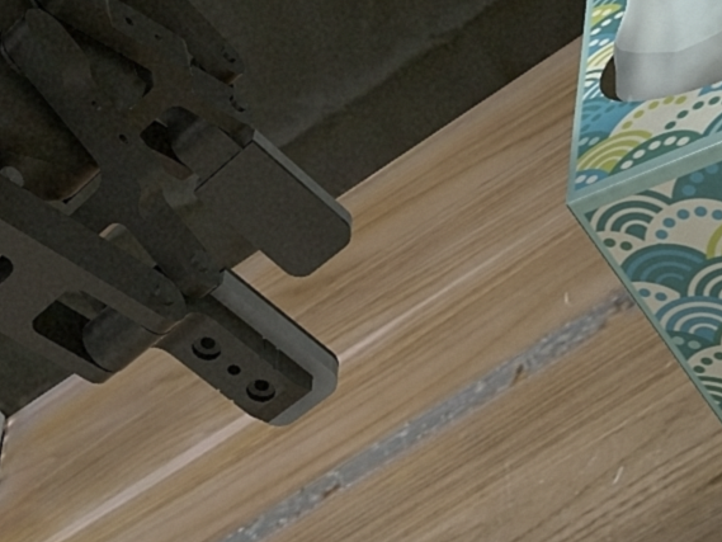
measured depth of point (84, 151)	12.2 inches
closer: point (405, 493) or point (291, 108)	Point (405, 493)
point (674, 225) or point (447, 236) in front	Point (674, 225)
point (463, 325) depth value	31.2 inches
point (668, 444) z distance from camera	25.3 inches
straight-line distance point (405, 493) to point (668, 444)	5.4 inches
